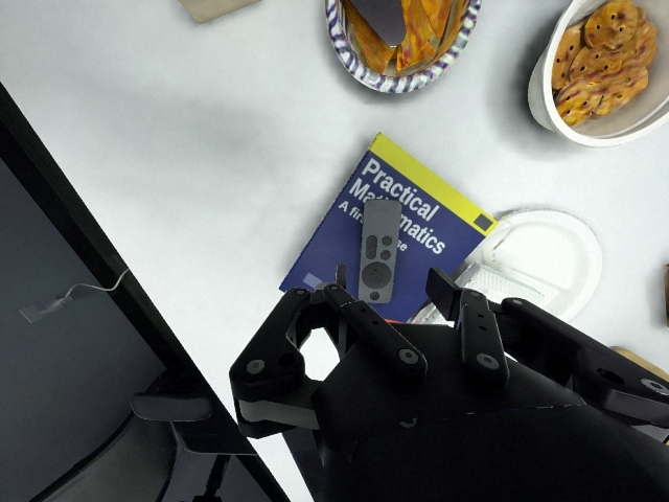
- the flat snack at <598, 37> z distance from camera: 20.8 centimeters
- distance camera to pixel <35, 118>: 28.3 centimeters
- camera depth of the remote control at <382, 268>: 27.3 centimeters
